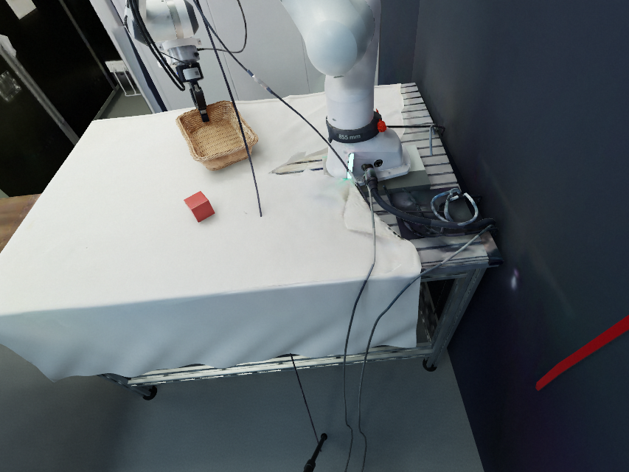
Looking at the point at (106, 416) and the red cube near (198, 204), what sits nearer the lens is the red cube near (198, 204).
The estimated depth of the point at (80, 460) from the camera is 1246 millimeters.
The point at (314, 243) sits 786 millimeters from the camera.
